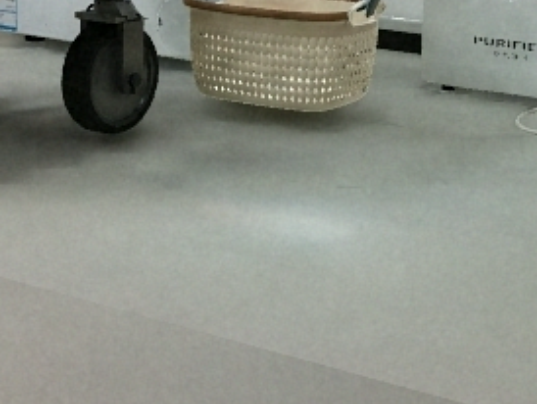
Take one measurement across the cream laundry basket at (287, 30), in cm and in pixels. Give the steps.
Real span ≈ 28.4 cm
Opposite edges: (190, 37), (373, 58)
Span in the image = √((373 - 190)² + (58 - 37)²) = 184 px
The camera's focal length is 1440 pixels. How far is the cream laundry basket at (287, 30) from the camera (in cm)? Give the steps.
Depth = focal length · real span / span in the image = 1440 · 28.4 / 184 = 222.3 cm
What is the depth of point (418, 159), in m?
2.014
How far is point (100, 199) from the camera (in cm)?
174.5
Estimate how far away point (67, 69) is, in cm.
201.0
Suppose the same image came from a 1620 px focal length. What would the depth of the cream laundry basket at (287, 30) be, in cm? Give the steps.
Depth = focal length · real span / span in the image = 1620 · 28.4 / 184 = 250.0 cm
